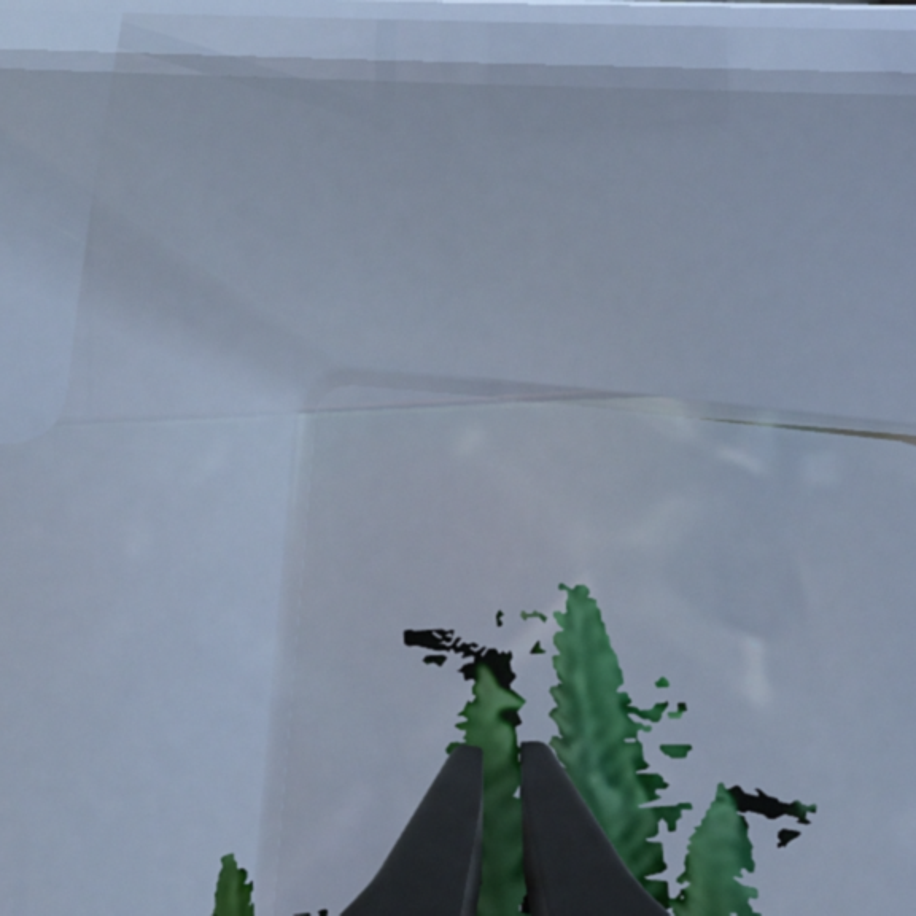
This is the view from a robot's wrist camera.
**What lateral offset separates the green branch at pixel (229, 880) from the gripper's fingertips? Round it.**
left: 4 cm

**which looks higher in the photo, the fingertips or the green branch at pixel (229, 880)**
the fingertips

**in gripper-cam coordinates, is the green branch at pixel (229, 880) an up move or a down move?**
down

